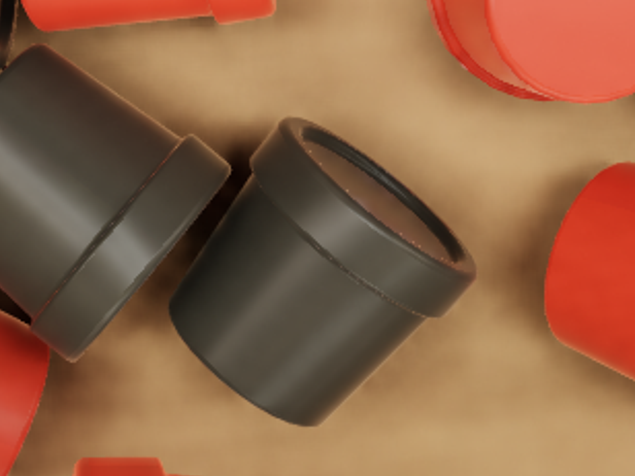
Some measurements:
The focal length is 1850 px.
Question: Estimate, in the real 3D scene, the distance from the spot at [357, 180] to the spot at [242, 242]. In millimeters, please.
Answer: 19 mm.

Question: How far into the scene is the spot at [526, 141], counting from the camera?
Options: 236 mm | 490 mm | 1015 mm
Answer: 236 mm

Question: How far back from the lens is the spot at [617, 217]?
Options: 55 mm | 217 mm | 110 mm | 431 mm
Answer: 217 mm

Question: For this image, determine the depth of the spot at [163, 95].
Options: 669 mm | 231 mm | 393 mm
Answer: 231 mm

